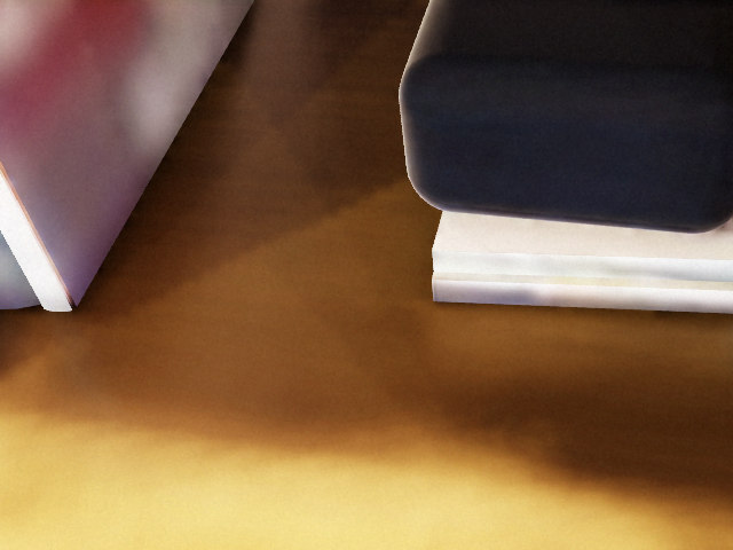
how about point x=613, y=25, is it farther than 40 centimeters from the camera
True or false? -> False
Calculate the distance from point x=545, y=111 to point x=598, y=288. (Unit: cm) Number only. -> 5.3
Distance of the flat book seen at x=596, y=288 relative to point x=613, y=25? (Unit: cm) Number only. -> 6.8
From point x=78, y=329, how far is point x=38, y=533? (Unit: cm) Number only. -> 6.7
